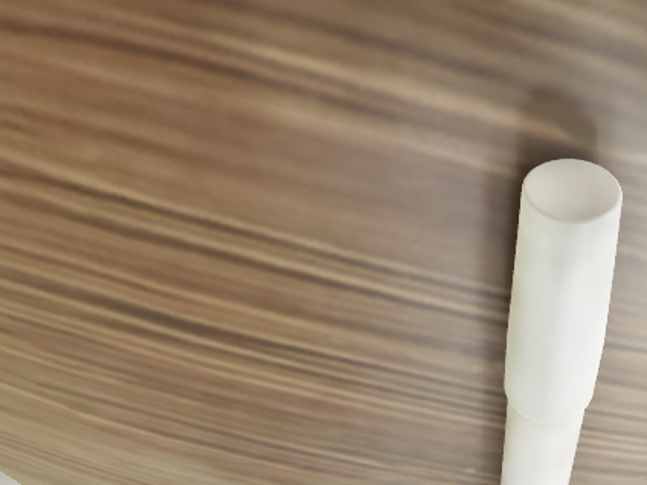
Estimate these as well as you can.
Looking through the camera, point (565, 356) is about 10.8 cm away.
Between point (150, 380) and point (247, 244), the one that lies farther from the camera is point (150, 380).
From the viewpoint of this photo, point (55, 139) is 11.5 cm away.
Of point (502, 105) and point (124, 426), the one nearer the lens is point (502, 105).
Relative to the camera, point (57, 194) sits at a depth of 12.4 cm.
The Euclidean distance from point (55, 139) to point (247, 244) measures 3.6 cm.
